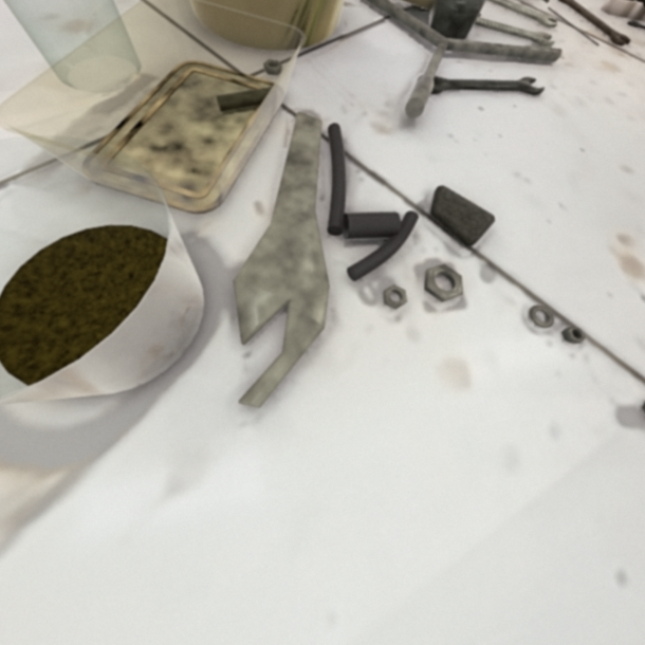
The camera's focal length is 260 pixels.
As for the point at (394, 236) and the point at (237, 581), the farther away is the point at (394, 236).
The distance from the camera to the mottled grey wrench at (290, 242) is 14.0 centimetres.
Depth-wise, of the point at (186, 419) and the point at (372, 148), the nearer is the point at (186, 419).
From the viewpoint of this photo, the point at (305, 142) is 16.5 centimetres away.
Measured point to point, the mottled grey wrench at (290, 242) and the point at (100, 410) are 11.7 centimetres apart.
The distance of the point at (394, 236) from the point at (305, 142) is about 9.3 centimetres.
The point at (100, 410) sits 11.4 centimetres from the camera.
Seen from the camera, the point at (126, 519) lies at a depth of 10.6 centimetres.
